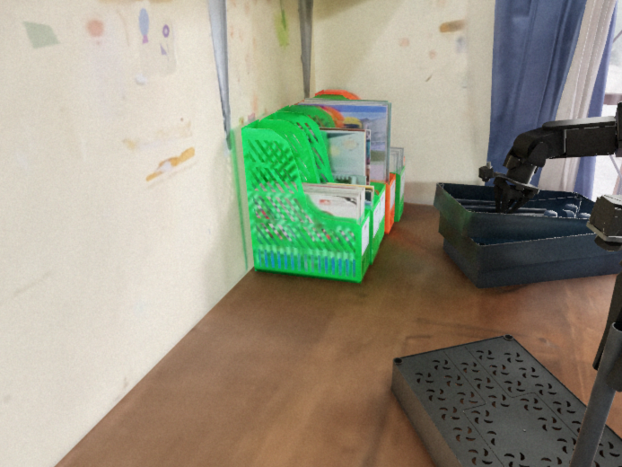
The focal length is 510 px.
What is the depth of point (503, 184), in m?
1.199
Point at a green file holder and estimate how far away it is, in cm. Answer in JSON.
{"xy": [303, 118], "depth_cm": 121.9}
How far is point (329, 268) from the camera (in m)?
1.159
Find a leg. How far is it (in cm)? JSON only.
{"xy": [613, 350], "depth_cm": 36.9}
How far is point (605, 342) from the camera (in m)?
0.384
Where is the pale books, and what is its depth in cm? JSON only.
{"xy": [339, 206], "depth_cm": 109.7}
